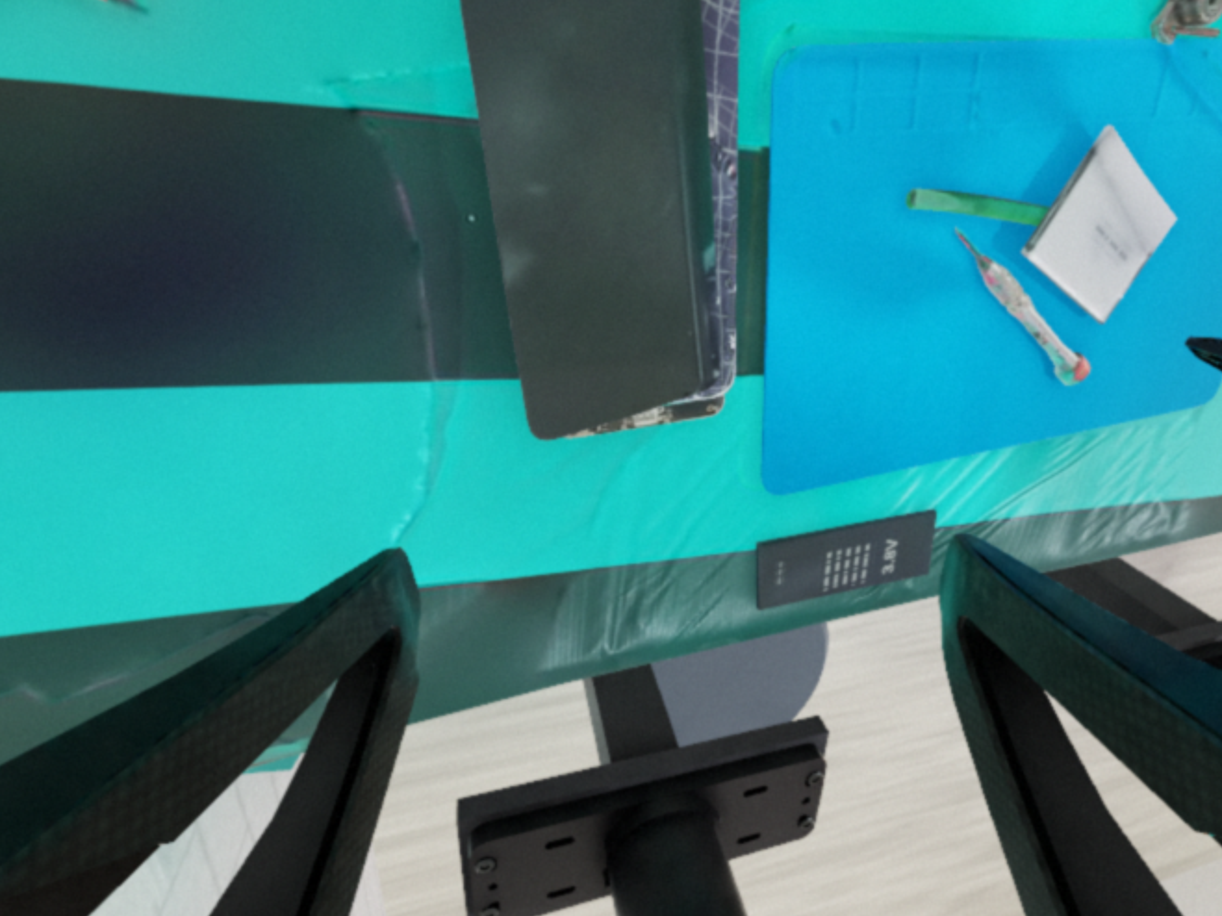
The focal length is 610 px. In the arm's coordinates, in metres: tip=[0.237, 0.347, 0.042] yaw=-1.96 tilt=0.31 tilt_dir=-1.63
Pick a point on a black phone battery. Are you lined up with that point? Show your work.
Black phone battery: at (783, 581)
Spot straight below the gripper: (562, 337)
Offset right in the picture: about 0.101 m
Offset up in the picture: about -0.150 m
Picture right, in the arm's axes = (cos(yaw), sin(yaw)) = (cos(-1.96), sin(-1.96)) = (-0.379, -0.925)
Picture up, in the arm's axes = (-sin(yaw), cos(yaw)) = (0.925, -0.379)
Move = offset right * picture right + offset up * picture up = 0.101 * (-0.379, -0.925) + (-0.150) * (0.925, -0.379) = (-0.177, -0.037) m
Target = tip + move = (0.237, 0.347) + (-0.177, -0.037) = (0.060, 0.310) m
Length of the move = sqrt((-0.177)^2 + (-0.037)^2) = 0.181 m
Lined up (within 0.02 m)? 0.181 >= 0.02, so no
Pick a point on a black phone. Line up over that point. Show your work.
Black phone: at (623, 169)
Spot straight below the gripper: (562, 337)
Offset right in the picture: about 0.027 m
Offset up in the picture: about 0.056 m
Picture right, in the arm's axes = (cos(yaw), sin(yaw)) = (cos(-1.96), sin(-1.96)) = (-0.379, -0.925)
Picture up, in the arm's axes = (-sin(yaw), cos(yaw)) = (0.925, -0.379)
Move = offset right * picture right + offset up * picture up = 0.027 * (-0.379, -0.925) + 0.056 * (0.925, -0.379) = (0.042, -0.046) m
Target = tip + move = (0.237, 0.347) + (0.042, -0.046) = (0.279, 0.301) m
Length of the move = sqrt(0.042^2 + (-0.046)^2) = 0.062 m
Already lined up (within 0.02 m)? 0.062 >= 0.02, so no
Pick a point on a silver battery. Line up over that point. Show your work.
Silver battery: at (1104, 251)
Spot straight below the gripper: (562, 337)
Offset right in the picture: about 0.255 m
Offset up in the picture: about 0.007 m
Picture right, in the arm's axes = (cos(yaw), sin(yaw)) = (cos(-1.96), sin(-1.96)) = (-0.379, -0.925)
Picture up, in the arm's axes = (-sin(yaw), cos(yaw)) = (0.925, -0.379)
Move = offset right * picture right + offset up * picture up = 0.255 * (-0.379, -0.925) + 0.007 * (0.925, -0.379) = (-0.090, -0.239) m
Target = tip + move = (0.237, 0.347) + (-0.090, -0.239) = (0.147, 0.108) m
Length of the move = sqrt((-0.090)^2 + (-0.239)^2) = 0.255 m
Already lined up (within 0.02 m)? 0.255 >= 0.02, so no
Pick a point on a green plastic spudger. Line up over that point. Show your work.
Green plastic spudger: at (1022, 210)
Spot straight below the gripper: (562, 337)
Offset right in the picture: about 0.205 m
Offset up in the picture: about 0.029 m
Picture right, in the arm's axes = (cos(yaw), sin(yaw)) = (cos(-1.96), sin(-1.96)) = (-0.379, -0.925)
Picture up, in the arm's axes = (-sin(yaw), cos(yaw)) = (0.925, -0.379)
Move = offset right * picture right + offset up * picture up = 0.205 * (-0.379, -0.925) + 0.029 * (0.925, -0.379) = (-0.051, -0.201) m
Target = tip + move = (0.237, 0.347) + (-0.051, -0.201) = (0.186, 0.146) m
Length of the move = sqrt((-0.051)^2 + (-0.201)^2) = 0.207 m
Already lined up (within 0.02 m)? 0.207 >= 0.02, so no
